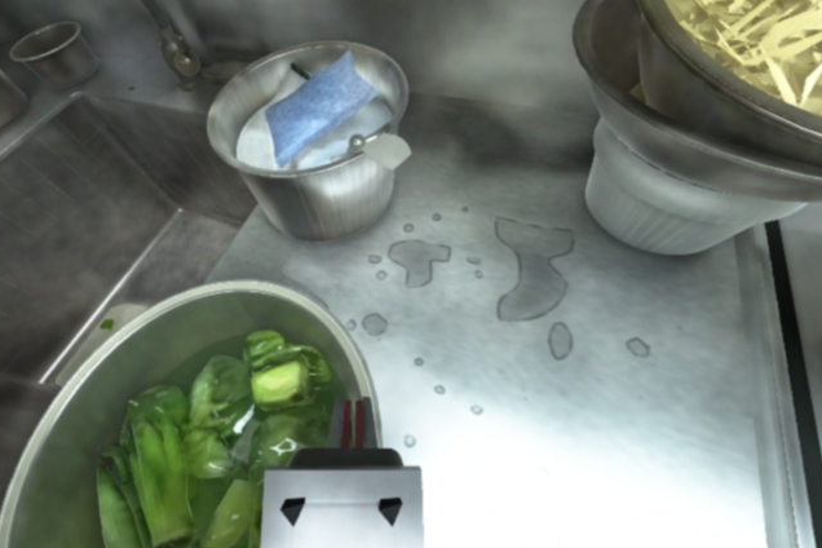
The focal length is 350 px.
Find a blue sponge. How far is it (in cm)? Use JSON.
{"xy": [336, 98], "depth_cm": 31.9}
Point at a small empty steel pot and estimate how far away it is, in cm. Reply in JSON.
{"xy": [45, 45], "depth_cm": 69.2}
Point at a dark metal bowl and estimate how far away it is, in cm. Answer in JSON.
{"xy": [770, 175], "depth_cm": 18.5}
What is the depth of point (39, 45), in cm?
68.5
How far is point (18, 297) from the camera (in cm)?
66.7
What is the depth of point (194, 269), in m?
0.84
